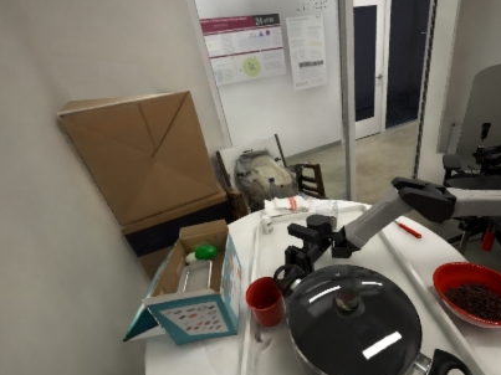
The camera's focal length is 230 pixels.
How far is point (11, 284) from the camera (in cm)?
49.4
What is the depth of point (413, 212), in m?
2.069
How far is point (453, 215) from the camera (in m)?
0.546
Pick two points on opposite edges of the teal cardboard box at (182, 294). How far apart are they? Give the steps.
Real size ≈ 29.9 cm
Opposite edges: (180, 343), (187, 227)
Apparent size = √((187 - 180)² + (343 - 227)²) = 116 px
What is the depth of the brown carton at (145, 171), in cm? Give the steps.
Real size ≈ 57.5 cm
Opposite edges: (120, 97), (159, 212)
Apparent size = √((159 - 120)² + (212 - 97)²) = 121 px
Depth = focal length × real size / apparent size = 230 × 57.5 / 121 = 109.3 cm
